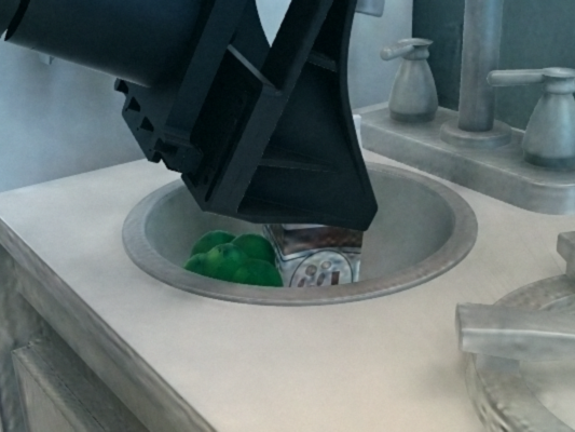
### Is the spout seen at 482,43 nearer than 0.7 m to the camera or not? (Y/N)
Y.

### Not the pixel distance, the real one: how far is the cupboard door seen at 48,408 from the tap handle seen at 406,98? (Unit: metres) Roughly is fine. Tell me briefly.
Just about 0.25 m.

### From where this photo was taken, how far away is point 295,100? (Unit: metres) Roughly is fine. Tell me briefly.
0.29 m, roughly.

### Between the tap handle seen at 406,98 and point 346,118, which is further from where the shot was taken? Answer in a sentence.
That would be the tap handle seen at 406,98.

### Okay, point 39,100 versus point 214,314: which one's closer to the camera? Answer in a sentence.
Point 214,314 is nearer the lens.

### How far apart, point to point, are point 39,100 and the spout seen at 482,43? (Unit: metres) Roughly is fine. Tell me briefly.
Somewhere around 0.22 m.

